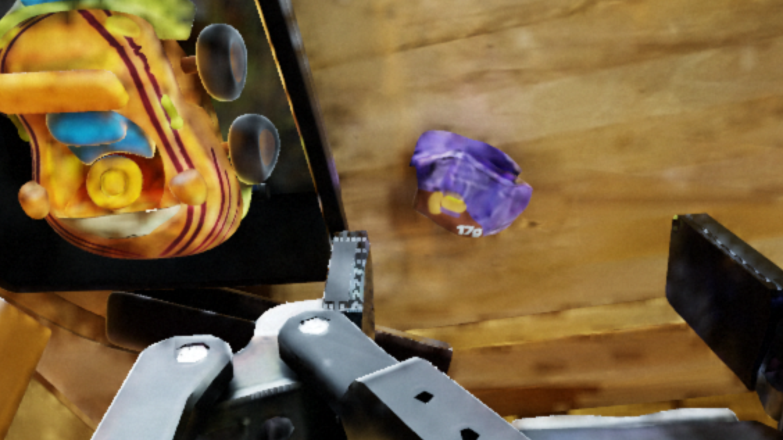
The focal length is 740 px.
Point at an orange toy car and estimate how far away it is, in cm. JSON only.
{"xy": [75, 56], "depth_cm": 24.0}
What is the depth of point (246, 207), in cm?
32.2
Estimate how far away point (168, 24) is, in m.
0.257
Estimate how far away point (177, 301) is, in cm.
41.4
